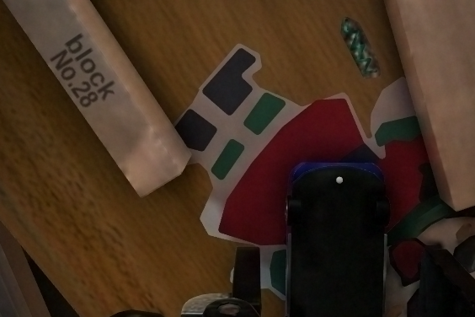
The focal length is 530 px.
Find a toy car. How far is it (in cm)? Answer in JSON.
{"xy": [347, 199], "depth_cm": 16.9}
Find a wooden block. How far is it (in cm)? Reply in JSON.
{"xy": [66, 29], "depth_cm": 14.2}
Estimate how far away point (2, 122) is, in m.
0.173
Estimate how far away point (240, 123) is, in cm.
17.4
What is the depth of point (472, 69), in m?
0.158
